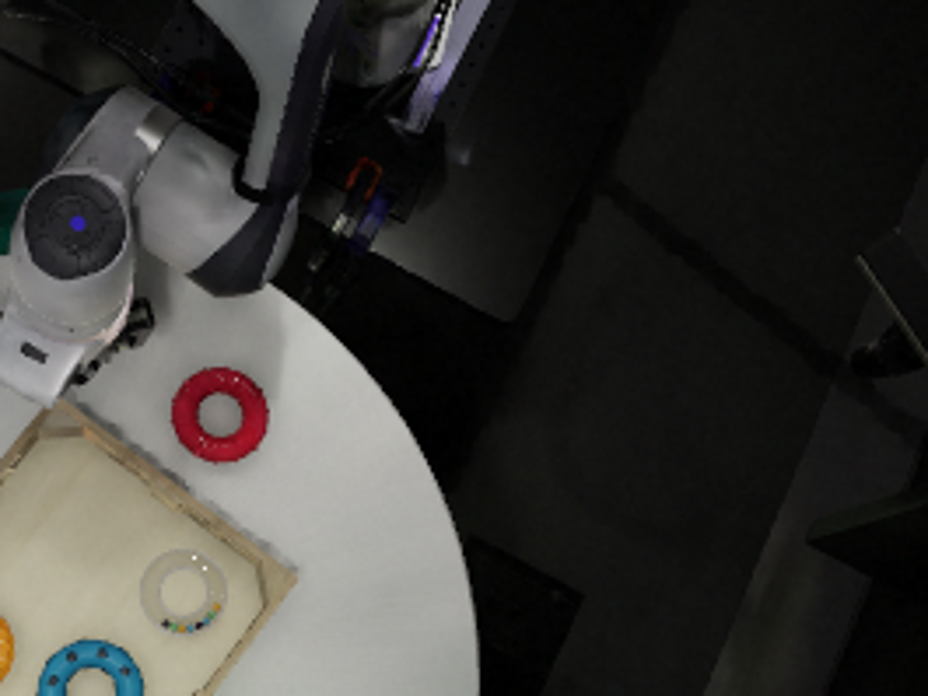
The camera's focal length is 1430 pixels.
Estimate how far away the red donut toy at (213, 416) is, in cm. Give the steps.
Actual size ≈ 9.2 cm
Opposite edges: (171, 416), (268, 416)
Apparent size = 268 - 171 = 97 px
Depth = focal length * actual size / apparent size = 1430 * 9.2 / 97 = 135.6 cm
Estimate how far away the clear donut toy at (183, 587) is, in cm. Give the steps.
Actual size ≈ 8.2 cm
Opposite edges: (183, 549), (183, 636)
Apparent size = 636 - 549 = 87 px
Depth = focal length * actual size / apparent size = 1430 * 8.2 / 87 = 134.8 cm
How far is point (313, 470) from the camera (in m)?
1.401
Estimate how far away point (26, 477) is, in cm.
134.3
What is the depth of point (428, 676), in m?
1.400
